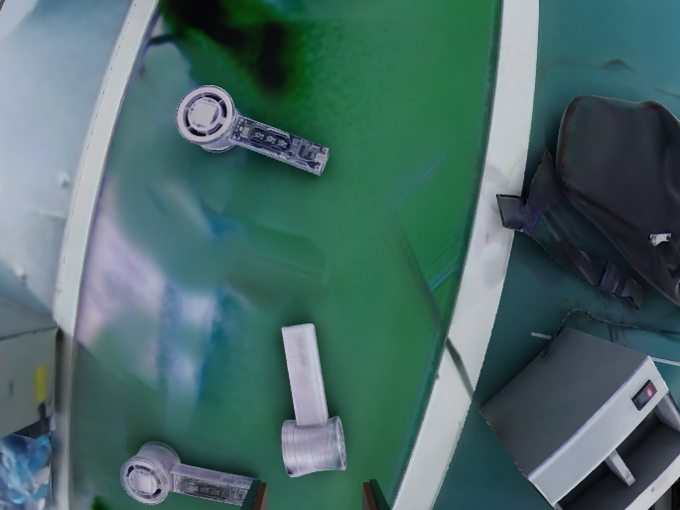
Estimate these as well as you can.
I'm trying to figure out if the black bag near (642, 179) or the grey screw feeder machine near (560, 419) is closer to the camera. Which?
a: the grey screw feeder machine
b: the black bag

a

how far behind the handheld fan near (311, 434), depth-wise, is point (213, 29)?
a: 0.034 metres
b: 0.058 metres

b

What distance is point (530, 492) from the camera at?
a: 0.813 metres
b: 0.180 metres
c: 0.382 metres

c

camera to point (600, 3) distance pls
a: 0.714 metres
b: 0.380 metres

b

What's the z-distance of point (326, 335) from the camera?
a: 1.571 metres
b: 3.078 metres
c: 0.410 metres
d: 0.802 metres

c

